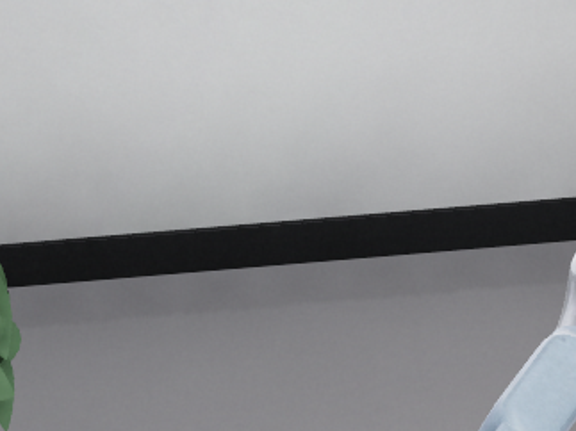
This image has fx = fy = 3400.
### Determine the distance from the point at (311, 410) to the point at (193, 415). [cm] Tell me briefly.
Roughly 18cm.

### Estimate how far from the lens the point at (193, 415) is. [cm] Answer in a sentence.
It's 517cm away.

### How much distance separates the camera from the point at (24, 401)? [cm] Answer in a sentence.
That's 523cm.

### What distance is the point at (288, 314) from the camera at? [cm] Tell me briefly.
542cm or so.

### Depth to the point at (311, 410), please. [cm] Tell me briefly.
Roughly 517cm from the viewpoint.

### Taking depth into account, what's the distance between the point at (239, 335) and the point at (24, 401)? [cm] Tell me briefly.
About 37cm.

